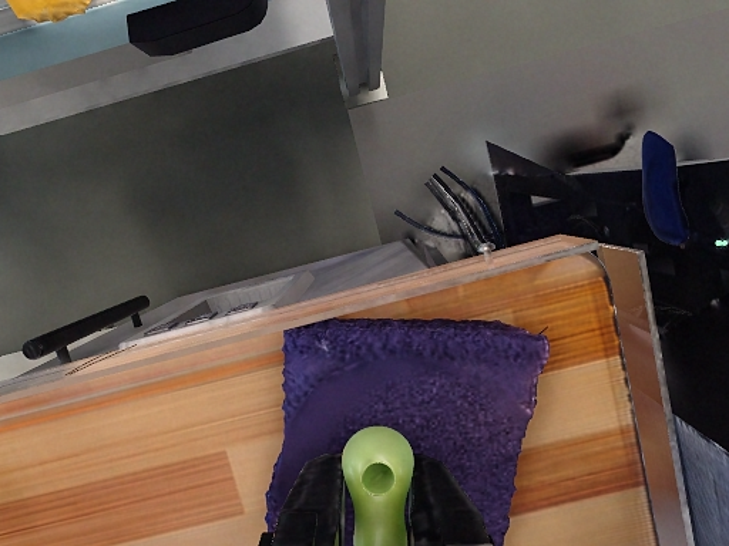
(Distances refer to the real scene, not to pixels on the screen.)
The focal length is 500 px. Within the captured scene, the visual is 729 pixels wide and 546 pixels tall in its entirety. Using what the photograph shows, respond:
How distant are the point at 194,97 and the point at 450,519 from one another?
0.69 m

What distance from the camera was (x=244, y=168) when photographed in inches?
28.08

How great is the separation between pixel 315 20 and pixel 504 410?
44.5 cm

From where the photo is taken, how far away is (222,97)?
700mm

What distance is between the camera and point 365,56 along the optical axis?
0.50m

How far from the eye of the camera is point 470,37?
0.68 m

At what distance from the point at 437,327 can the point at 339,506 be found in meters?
0.08

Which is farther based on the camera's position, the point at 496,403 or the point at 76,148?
the point at 76,148

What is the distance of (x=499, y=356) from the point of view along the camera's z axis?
19.4 centimetres

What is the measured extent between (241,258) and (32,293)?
1.040 feet

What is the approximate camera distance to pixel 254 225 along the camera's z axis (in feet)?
2.38

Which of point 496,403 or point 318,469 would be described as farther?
point 496,403

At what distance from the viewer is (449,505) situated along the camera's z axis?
14.6 centimetres

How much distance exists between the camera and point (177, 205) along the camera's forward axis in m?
0.72

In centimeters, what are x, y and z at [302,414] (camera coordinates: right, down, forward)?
(-2.4, 5.5, 19.5)

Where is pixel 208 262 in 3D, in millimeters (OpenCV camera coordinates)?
(-227, -16, 733)

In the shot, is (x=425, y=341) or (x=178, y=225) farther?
(x=178, y=225)
